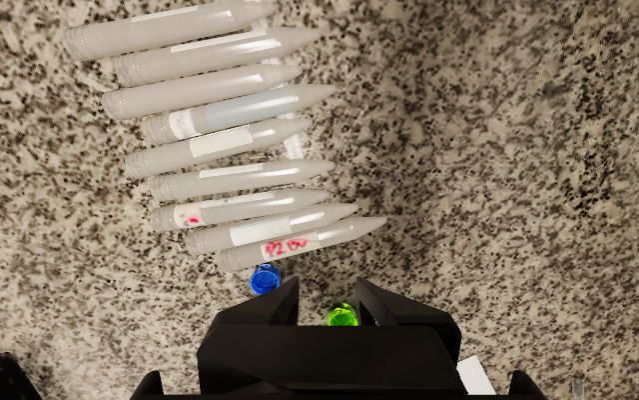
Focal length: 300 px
Input: From the jaws, how far left or right is the clear tube located at (171,126)? Answer in millimetres. Leave out the unit. Positive means left.
Output: 93
Input: From the jaws, how far left or right is the translucent plastic tube located at (88,39)? Answer in millimetres. Leave out the unit. Use signs: + is left.
Output: 132
Input: From the jaws, how far left or right is pixel (504,346)? Answer in millimetres. Leave out the unit. Positive means left.
Output: -149
Input: From the jaws, how far left or right is pixel (445,106)? Answer in millimetres. Leave out the unit. Positive means left.
Output: -77
